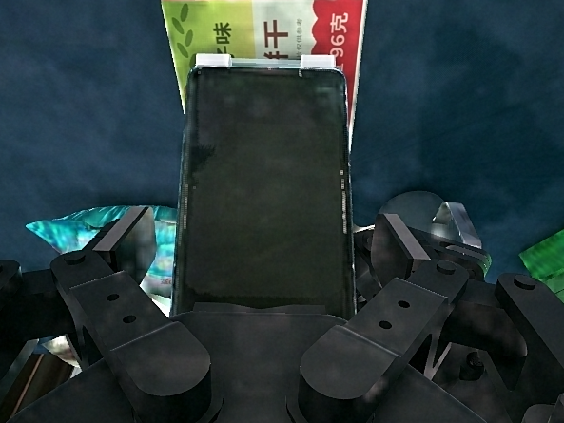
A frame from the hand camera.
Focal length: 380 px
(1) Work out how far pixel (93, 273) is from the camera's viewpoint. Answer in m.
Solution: ~0.097m
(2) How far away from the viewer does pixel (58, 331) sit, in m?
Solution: ~0.103m
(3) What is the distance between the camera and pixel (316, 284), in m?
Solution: ~0.156m
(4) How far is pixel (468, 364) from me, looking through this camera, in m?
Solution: ~0.187m
